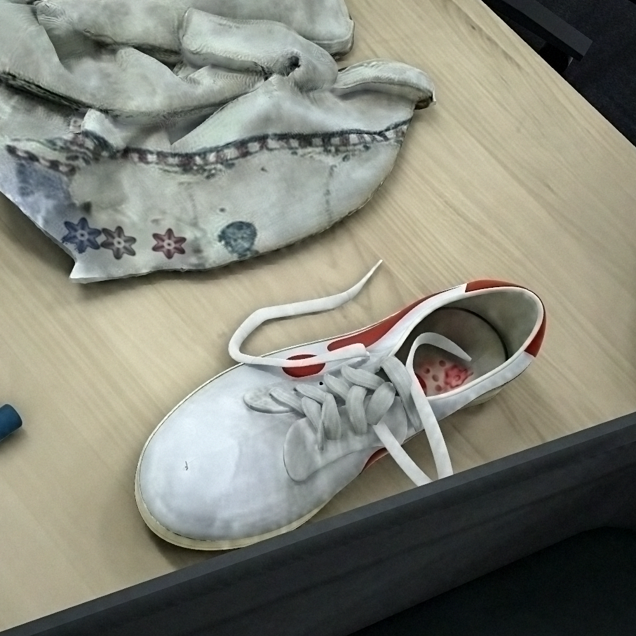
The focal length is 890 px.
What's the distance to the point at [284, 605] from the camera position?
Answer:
roughly 0.173 meters
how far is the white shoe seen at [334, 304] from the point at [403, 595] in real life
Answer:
roughly 0.345 meters
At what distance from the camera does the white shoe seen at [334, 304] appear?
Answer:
roughly 0.534 meters
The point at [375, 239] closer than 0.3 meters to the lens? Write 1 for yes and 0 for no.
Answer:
0
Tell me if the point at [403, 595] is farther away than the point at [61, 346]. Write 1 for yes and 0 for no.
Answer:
0
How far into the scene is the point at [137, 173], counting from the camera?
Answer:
roughly 0.536 meters
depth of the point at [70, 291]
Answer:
roughly 0.498 meters
